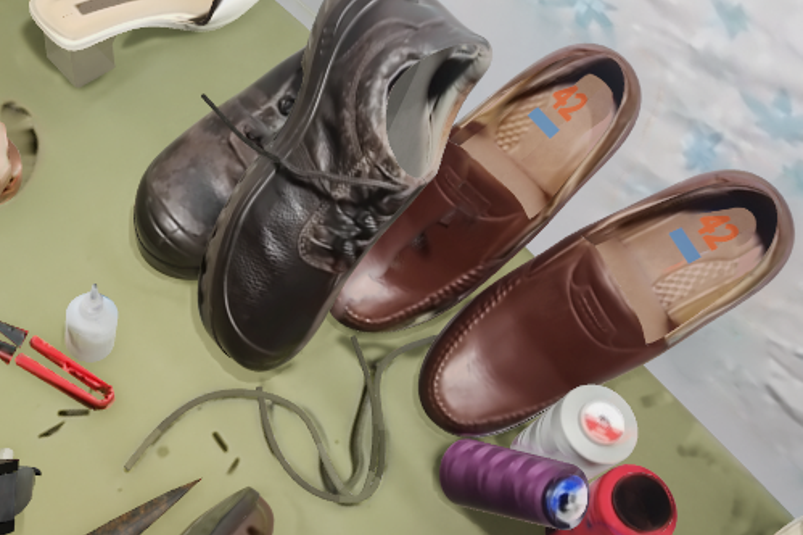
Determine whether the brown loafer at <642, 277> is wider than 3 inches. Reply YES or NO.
YES

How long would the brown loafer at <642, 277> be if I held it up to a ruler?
10.9 inches

